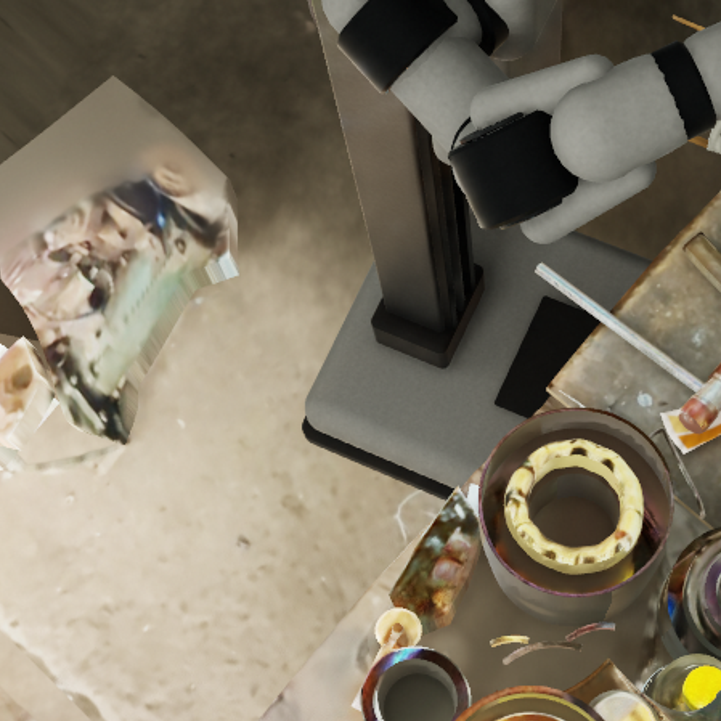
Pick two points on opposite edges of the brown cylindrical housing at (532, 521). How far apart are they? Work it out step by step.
True size ≈ 19.9 cm
Opposite edges: (481, 474), (625, 608)
Size in the image = √((625 − 481)² + (608 − 474)²) = 197 px
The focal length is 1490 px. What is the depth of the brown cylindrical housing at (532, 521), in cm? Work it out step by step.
Distance from the camera = focal length × true size / size in the image = 1490 × 19.9 / 197 = 150.5 cm
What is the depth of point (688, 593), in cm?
143.1
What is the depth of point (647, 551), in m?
1.433
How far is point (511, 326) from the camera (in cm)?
238.9
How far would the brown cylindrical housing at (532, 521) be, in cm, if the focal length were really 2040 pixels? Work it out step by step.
Distance from the camera = focal length × true size / size in the image = 2040 × 19.9 / 197 = 206.1 cm
